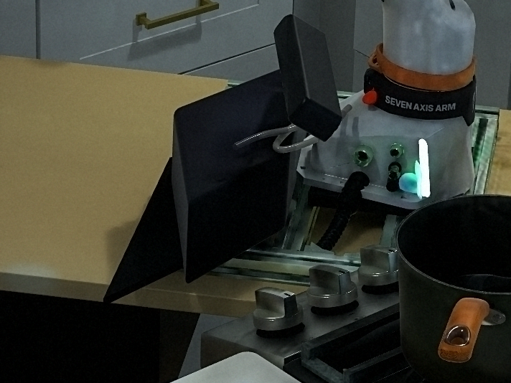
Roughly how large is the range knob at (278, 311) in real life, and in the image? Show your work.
True size: about 4.3 cm
Endpoints: (276, 329), (281, 289)
Apparent size = sqrt((281 - 276)^2 + (329 - 289)^2) = 40 px
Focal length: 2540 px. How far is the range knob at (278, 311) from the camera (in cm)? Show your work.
Depth = focal length * true size / apparent size = 2540 * 4.3 / 40 = 273.1 cm
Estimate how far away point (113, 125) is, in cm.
336.1
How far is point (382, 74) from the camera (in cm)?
310.7
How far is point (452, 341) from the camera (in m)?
2.204
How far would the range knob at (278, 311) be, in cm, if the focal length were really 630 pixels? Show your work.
Depth = focal length * true size / apparent size = 630 * 4.3 / 40 = 67.7 cm
